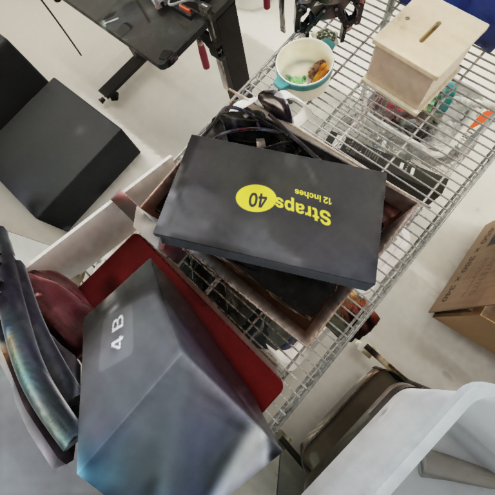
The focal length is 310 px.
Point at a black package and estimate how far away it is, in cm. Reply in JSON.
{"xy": [255, 185], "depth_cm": 40.0}
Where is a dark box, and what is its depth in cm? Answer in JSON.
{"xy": [145, 354], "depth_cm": 31.4}
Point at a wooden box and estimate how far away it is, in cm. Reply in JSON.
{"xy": [412, 60], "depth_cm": 58.6}
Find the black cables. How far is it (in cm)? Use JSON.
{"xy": [298, 147], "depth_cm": 47.9}
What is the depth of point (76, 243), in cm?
49.8
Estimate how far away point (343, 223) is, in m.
0.378
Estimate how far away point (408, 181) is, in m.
1.132
